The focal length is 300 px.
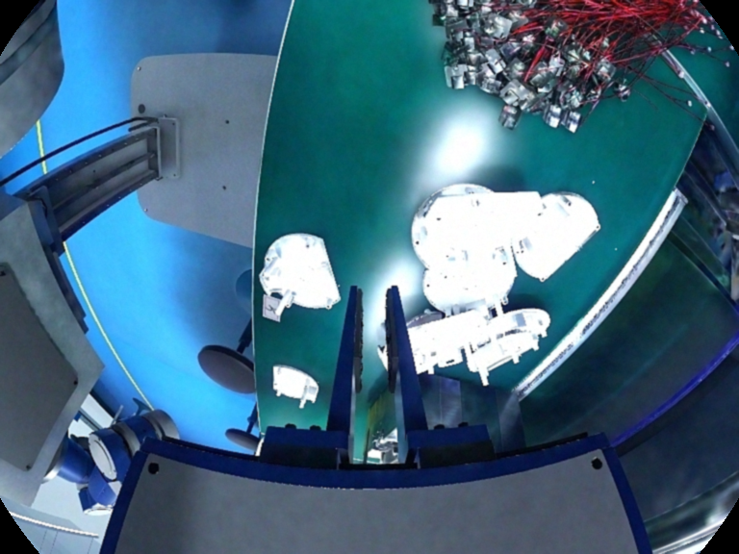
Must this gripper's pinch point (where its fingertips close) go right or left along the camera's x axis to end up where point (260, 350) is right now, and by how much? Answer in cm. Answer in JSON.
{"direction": "left", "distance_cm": 14.7}

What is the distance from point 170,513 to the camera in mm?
49

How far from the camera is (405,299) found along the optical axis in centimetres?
28.1

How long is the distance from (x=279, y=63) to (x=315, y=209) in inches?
4.70

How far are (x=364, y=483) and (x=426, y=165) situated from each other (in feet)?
0.65

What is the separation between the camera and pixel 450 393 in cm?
32.5

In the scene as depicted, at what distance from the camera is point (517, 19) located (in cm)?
12.0

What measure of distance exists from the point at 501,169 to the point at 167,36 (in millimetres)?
1305

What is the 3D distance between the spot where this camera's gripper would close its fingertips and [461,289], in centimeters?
12.7

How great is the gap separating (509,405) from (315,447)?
0.35 metres

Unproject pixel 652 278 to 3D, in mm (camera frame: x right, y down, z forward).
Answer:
(324, 2, 230)

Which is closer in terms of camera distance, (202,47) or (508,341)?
(508,341)

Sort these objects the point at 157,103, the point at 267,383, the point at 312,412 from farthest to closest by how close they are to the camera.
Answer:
1. the point at 157,103
2. the point at 312,412
3. the point at 267,383

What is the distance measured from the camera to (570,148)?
0.566ft

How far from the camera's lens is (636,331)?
10.96 inches

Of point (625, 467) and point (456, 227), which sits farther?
point (625, 467)

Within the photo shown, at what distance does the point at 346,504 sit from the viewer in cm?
5.9

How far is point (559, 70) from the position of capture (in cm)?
13.7

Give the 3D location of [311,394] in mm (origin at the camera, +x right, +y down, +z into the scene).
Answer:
(-83, 169, 397)

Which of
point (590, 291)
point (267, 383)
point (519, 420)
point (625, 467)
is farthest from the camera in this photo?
point (625, 467)

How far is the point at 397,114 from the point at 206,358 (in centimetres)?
111.5

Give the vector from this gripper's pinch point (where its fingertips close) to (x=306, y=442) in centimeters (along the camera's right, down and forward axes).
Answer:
(-2.1, 3.3, -8.7)

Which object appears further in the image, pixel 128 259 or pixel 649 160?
pixel 128 259

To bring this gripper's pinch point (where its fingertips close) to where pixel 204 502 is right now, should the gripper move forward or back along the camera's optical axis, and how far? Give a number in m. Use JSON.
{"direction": "back", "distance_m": 0.110}

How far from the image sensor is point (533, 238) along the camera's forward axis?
0.22 metres

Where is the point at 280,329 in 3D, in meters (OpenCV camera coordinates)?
(-0.104, 0.061, 0.333)

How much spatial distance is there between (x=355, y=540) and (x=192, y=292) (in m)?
1.75
